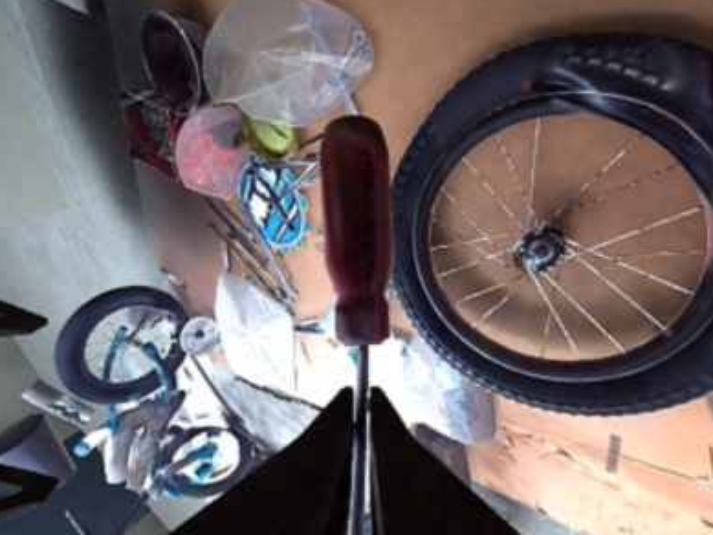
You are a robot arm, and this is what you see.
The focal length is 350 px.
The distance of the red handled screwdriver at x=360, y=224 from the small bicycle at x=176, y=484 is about one thousand five hundred ninety-five millimetres.
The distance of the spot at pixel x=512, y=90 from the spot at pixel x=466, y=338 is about three hundred fourteen millimetres.
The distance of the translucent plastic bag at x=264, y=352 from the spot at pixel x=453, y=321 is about five hundred ninety-two millimetres.
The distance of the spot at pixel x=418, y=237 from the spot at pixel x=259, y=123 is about three hundred ninety millimetres.
